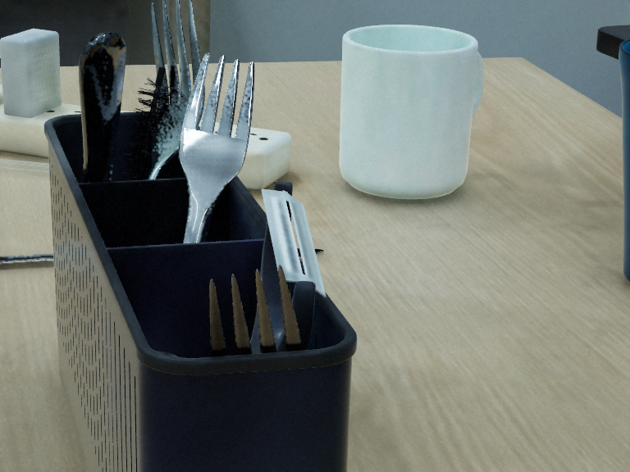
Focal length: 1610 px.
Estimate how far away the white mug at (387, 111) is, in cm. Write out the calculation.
Physical size ≈ 7.9 cm
Edges: (340, 110), (475, 113)
Size in pixels = √((475 - 340)² + (113 - 110)²) = 135 px
Distance = focal length · physical size / size in pixels = 1610 · 7.9 / 135 = 94.2 cm
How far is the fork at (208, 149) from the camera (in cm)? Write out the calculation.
Physical size ≈ 2.4 cm
Edges: (178, 144), (245, 157)
Size in pixels = √((245 - 178)² + (157 - 144)²) = 68 px
Distance = focal length · physical size / size in pixels = 1610 · 2.4 / 68 = 56.8 cm
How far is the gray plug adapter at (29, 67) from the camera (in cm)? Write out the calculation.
Physical size ≈ 5.7 cm
Edges: (28, 29), (32, 117)
Size in pixels = √((32 - 28)² + (117 - 29)²) = 88 px
Distance = focal length · physical size / size in pixels = 1610 · 5.7 / 88 = 104.3 cm
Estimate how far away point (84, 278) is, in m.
0.550
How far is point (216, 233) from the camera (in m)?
0.586
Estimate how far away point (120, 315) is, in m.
0.455
